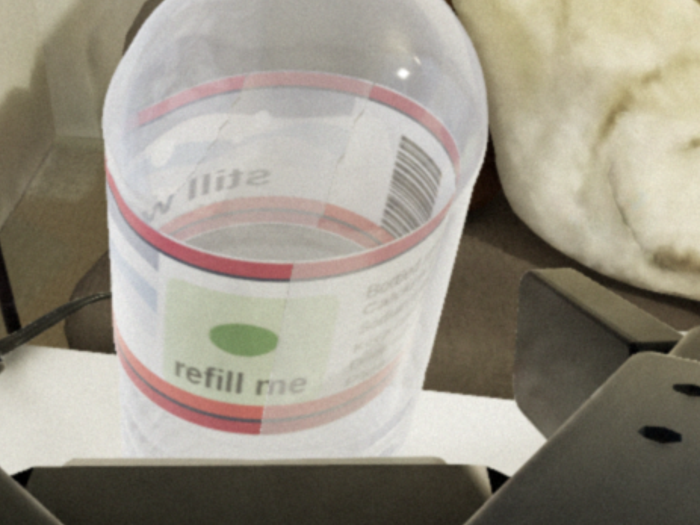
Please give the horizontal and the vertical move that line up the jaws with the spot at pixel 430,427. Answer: 0.058 metres to the right and 0.073 metres down
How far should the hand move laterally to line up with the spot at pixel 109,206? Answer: 0.024 metres to the left
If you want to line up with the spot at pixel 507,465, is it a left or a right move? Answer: Right
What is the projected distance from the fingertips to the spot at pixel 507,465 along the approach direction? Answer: 0.103 metres
